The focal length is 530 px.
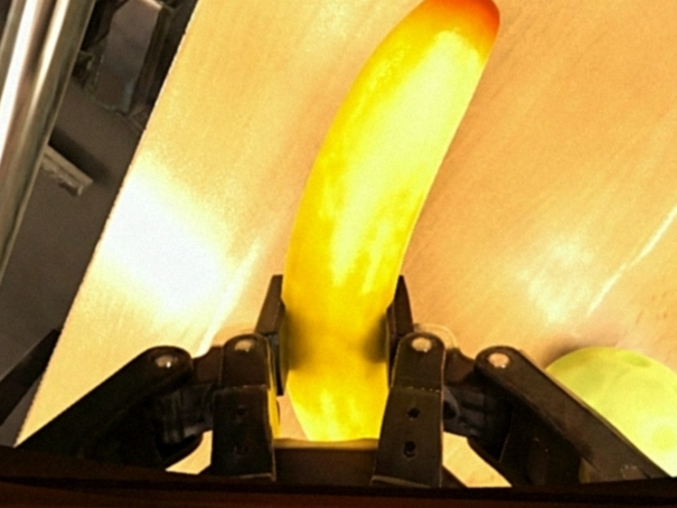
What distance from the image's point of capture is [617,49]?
176 mm

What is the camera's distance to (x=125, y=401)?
118 millimetres

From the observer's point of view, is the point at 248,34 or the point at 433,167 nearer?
the point at 433,167

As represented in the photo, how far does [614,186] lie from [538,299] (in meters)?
0.054

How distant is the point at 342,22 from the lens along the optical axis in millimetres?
175

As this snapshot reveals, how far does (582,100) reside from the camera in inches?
7.23

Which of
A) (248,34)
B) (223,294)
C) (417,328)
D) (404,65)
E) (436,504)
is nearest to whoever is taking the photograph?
(436,504)

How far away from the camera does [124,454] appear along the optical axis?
11.7 centimetres

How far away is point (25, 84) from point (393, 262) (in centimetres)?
16.1

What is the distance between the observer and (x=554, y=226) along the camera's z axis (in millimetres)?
204

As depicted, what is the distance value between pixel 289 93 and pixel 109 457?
12.5cm

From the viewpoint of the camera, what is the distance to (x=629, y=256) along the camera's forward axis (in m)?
0.209

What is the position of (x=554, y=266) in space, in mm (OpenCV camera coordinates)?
(87, 5, 212)

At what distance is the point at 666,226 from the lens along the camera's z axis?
0.668 ft

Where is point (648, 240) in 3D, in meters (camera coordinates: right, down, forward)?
(0.123, -0.006, 0.206)

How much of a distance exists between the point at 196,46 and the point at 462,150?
9.9cm

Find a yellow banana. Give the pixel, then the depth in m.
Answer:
(440, 49), 0.125 m

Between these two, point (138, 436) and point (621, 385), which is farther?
point (621, 385)
